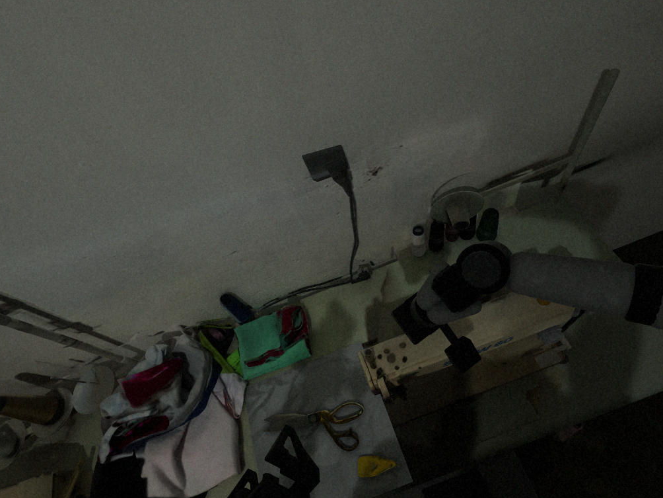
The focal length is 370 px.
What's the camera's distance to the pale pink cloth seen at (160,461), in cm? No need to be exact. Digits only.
86

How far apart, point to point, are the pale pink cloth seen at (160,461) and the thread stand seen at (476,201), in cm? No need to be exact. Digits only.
95

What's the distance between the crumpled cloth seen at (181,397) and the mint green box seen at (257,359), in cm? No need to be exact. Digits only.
20

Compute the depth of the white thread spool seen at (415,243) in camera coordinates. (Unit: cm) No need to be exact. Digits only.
101

